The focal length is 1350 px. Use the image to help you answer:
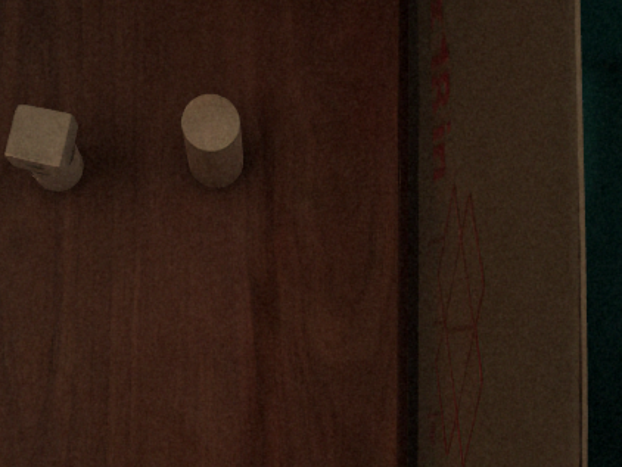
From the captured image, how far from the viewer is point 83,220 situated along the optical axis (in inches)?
30.44

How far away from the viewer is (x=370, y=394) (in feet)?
2.532

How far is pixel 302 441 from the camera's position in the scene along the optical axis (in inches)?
30.16

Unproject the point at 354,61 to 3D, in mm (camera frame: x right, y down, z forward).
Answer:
(25, -100, 795)

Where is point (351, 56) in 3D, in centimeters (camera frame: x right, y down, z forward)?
(2.4, -10.3, 79.5)

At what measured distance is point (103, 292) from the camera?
0.769m

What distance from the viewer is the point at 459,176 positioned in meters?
0.765

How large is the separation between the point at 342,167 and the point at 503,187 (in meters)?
0.113

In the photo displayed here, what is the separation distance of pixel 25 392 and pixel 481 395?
25.5 centimetres

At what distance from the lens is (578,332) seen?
628 millimetres

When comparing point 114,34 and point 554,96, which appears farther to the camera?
point 114,34

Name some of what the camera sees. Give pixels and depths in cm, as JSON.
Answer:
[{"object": "wooden cube", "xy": [47, 148], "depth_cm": 68.6}, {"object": "tall wooden cylinder", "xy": [208, 112], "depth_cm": 72.4}]

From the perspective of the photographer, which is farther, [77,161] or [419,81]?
[419,81]

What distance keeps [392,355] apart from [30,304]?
0.685ft

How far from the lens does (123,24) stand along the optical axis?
78.9cm

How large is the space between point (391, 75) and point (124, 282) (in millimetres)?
196

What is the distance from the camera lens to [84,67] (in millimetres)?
784

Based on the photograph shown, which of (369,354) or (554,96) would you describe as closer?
(554,96)
